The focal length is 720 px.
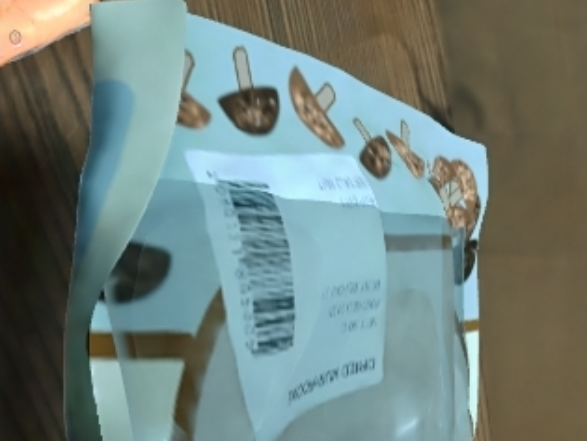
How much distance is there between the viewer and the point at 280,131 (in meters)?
0.102

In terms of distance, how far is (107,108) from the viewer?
0.243 ft

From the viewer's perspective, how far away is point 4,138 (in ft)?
0.733

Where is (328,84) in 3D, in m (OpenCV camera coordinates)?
(0.006, -0.022, 0.116)

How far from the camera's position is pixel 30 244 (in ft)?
0.760

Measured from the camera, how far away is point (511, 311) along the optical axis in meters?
0.484

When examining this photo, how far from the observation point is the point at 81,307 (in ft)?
0.220

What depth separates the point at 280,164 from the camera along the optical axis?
0.097 metres

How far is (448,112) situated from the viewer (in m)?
0.463

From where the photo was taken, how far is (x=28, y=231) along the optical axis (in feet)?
0.758
